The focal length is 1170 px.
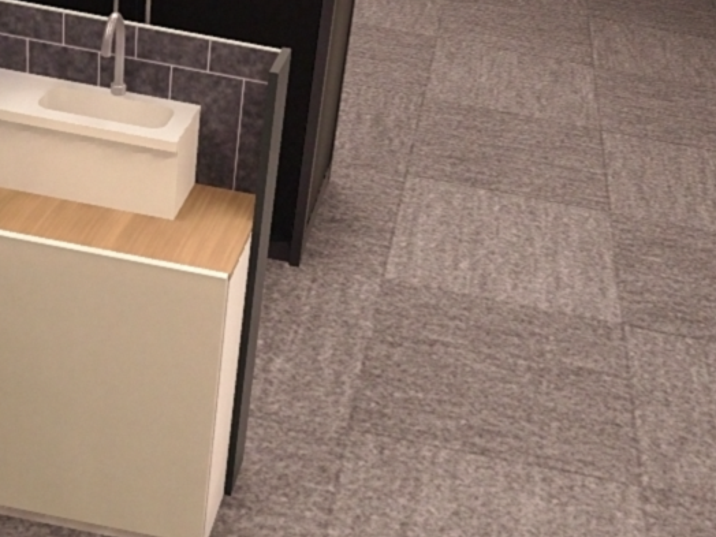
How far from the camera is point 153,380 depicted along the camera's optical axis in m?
1.533

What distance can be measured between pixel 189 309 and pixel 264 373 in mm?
632

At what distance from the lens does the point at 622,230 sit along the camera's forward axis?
2751 millimetres

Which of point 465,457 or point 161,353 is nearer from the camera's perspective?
point 161,353

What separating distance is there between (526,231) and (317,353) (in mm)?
734

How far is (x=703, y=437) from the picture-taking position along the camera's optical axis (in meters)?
2.104

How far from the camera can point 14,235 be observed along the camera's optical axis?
4.767 ft

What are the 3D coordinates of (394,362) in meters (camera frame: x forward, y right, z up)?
(2.168, 0.067, -0.174)

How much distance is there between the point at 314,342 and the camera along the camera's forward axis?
2.188 meters

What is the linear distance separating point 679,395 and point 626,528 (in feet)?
1.371

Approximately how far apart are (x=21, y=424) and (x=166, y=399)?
0.711 ft

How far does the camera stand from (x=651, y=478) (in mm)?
1985

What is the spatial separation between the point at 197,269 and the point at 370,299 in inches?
36.37

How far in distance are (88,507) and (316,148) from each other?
90.3cm

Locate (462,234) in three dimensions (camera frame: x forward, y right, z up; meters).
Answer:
(2.624, 0.234, 0.077)

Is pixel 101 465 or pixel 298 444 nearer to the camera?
pixel 101 465

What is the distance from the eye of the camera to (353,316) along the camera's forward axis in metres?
2.280

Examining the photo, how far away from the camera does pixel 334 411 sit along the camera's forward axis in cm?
202.0

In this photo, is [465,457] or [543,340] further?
[543,340]

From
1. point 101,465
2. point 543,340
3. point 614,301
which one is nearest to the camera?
point 101,465

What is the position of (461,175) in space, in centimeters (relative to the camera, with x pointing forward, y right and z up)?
(287.8, 25.4, 22.8)

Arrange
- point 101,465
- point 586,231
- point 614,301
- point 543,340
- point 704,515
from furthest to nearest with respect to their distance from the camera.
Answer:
point 586,231
point 614,301
point 543,340
point 704,515
point 101,465

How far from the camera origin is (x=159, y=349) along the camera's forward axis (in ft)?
4.940
